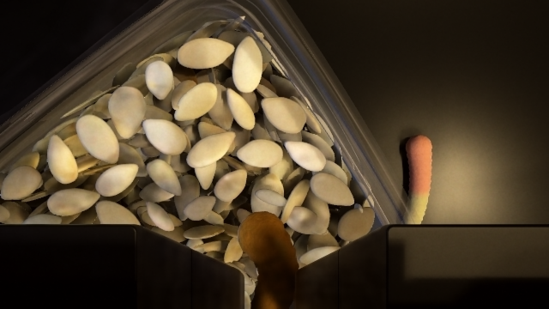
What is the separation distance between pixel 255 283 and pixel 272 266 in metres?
0.087

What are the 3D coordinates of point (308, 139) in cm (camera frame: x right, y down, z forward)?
(1.3, -0.6, 16.4)

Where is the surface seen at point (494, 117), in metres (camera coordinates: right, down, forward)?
(0.108, -0.018, 0.215)

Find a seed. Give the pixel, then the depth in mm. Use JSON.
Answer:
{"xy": [205, 50], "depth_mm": 146}

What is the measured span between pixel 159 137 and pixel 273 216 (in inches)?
2.67

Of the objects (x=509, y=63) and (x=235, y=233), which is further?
(x=509, y=63)

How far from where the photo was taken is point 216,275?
8.3cm

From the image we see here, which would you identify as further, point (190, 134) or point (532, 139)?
point (532, 139)

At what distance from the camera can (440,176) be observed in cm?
22.6

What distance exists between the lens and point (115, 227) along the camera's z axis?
1.93 inches

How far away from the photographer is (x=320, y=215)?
16.9 centimetres

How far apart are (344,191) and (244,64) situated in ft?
0.196

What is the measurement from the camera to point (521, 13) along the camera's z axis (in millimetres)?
198

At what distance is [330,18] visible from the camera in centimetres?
19.7

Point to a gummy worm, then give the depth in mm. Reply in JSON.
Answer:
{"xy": [254, 239], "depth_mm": 104}

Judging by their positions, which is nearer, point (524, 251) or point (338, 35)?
point (524, 251)

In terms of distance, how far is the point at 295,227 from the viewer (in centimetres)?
17.0

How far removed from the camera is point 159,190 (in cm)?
17.0

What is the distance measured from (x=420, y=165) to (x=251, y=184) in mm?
88
